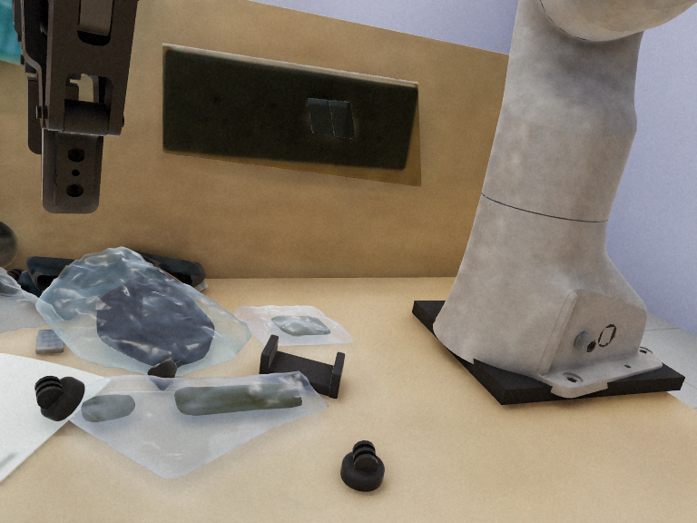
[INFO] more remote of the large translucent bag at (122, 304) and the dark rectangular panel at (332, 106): The dark rectangular panel.
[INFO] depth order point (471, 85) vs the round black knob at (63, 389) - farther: Point (471, 85).
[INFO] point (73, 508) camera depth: 0.269 m.
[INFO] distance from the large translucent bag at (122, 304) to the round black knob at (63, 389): 0.111 m.
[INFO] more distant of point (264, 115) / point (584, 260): Point (264, 115).
